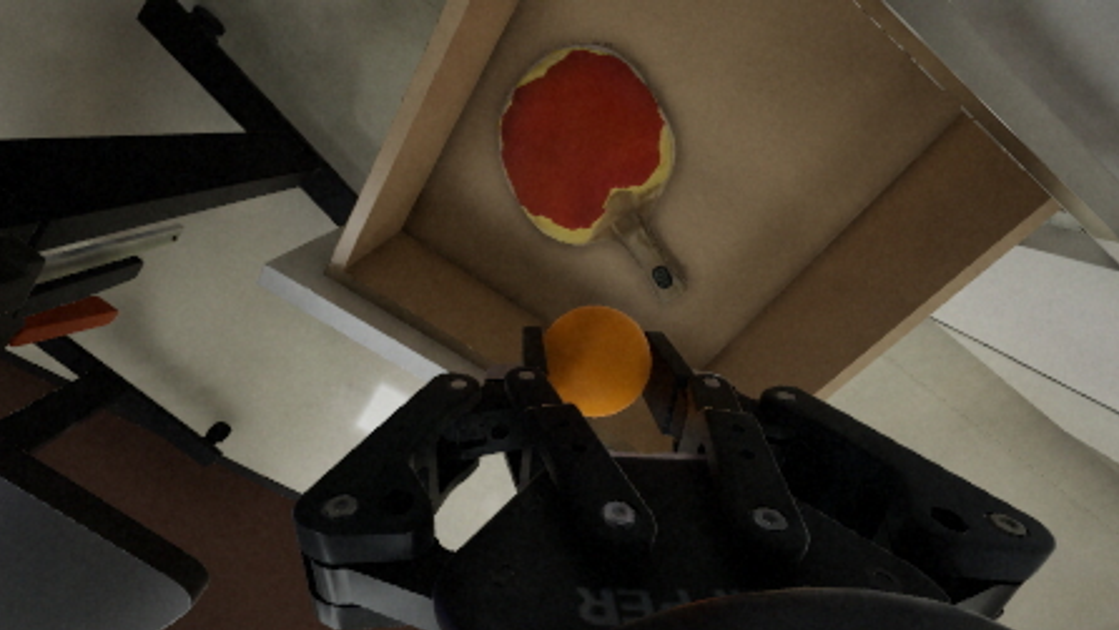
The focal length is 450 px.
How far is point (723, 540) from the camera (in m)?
0.079
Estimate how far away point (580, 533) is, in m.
0.076
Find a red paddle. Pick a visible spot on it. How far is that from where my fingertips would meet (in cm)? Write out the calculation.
Where the fingertips would meet: at (589, 351), depth ≈ 17.3 cm
Red paddle: at (613, 169), depth ≈ 42.3 cm
Forward = object depth - fingertip depth = 42.3 - 17.3 = 25.0 cm
Right of the fingertips ≈ 6.3 cm
Down from the fingertips ≈ -17.6 cm
Straight-line distance = √(forward² + right² + down²) = √(25.0² + 6.3² + (-17.6)²) = 31.2 cm
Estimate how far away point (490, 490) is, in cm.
129.1
